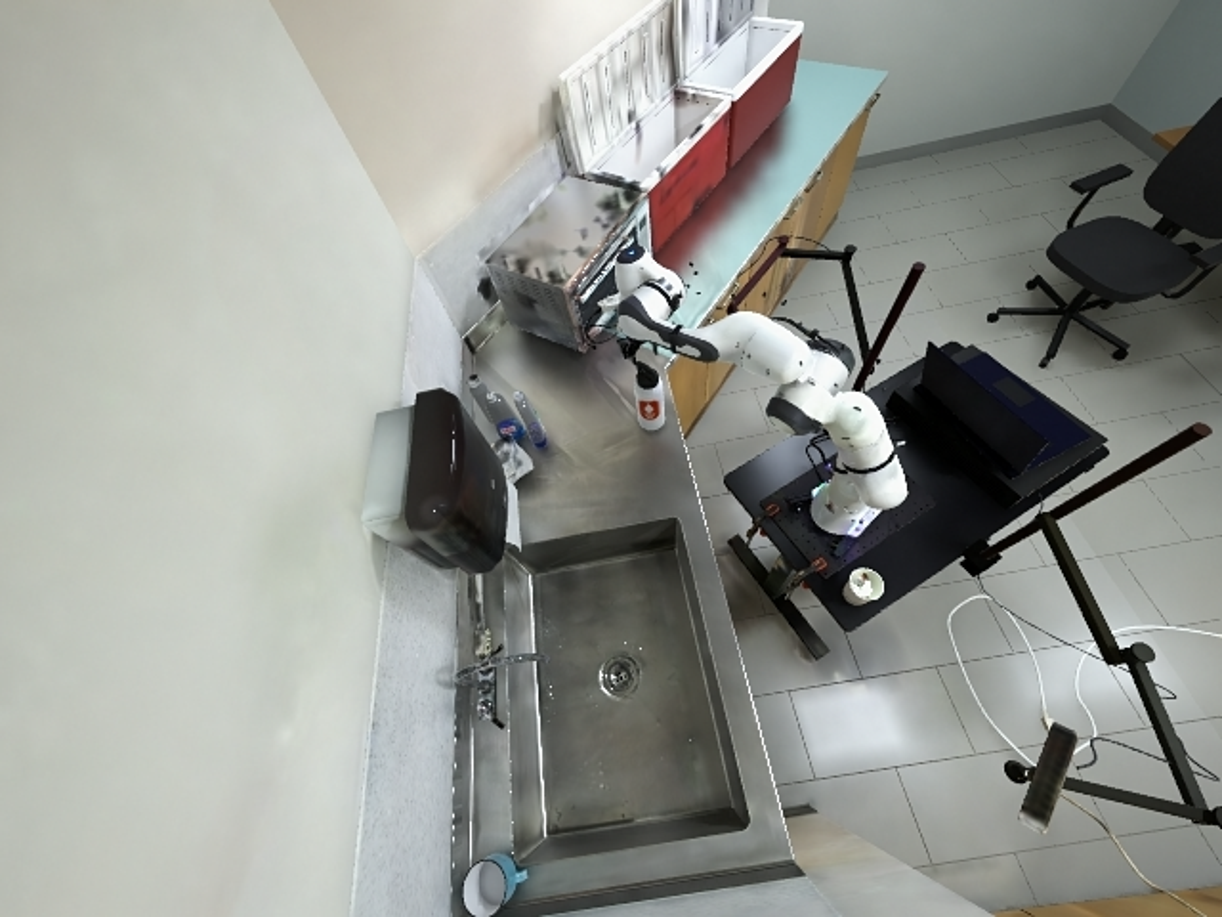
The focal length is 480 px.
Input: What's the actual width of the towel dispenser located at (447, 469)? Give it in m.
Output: 0.357 m
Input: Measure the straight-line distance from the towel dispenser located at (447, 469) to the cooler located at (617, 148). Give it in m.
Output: 1.684 m
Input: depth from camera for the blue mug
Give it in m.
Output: 1.113 m
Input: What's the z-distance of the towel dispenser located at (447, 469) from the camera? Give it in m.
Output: 1.007 m
